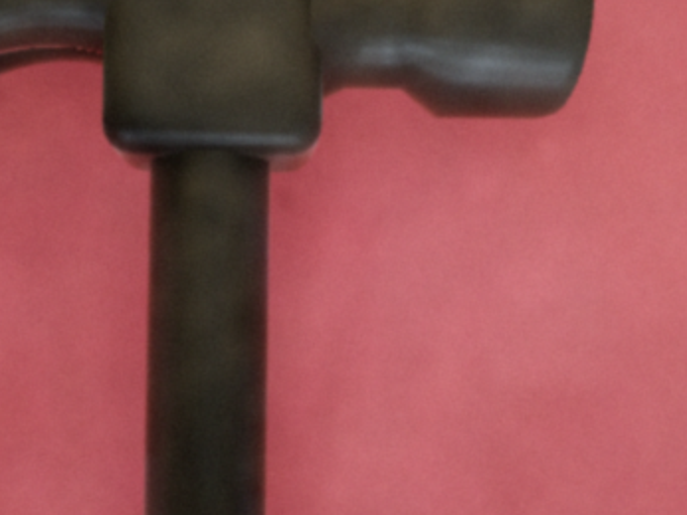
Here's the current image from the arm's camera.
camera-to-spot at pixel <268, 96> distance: 8.9 cm
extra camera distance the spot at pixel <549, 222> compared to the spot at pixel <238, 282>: 3.5 cm
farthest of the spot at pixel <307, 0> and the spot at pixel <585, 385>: The spot at pixel <585, 385>
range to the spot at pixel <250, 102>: 8.9 cm
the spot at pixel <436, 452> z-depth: 12.3 cm
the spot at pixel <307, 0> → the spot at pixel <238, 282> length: 3.1 cm
